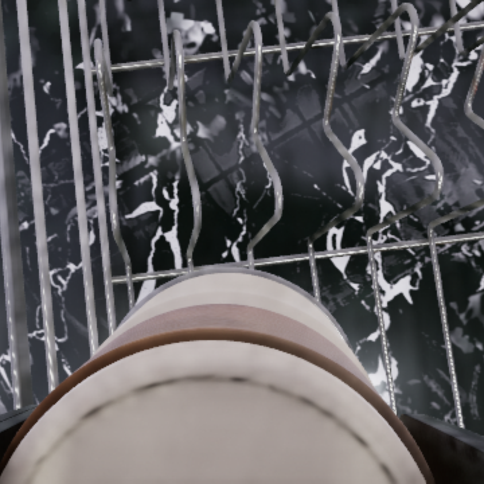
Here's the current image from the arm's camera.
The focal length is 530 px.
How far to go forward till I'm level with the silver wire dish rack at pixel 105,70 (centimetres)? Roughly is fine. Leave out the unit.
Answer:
17
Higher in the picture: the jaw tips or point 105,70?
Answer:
point 105,70
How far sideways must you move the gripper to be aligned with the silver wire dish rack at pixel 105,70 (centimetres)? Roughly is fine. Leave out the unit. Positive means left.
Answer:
5
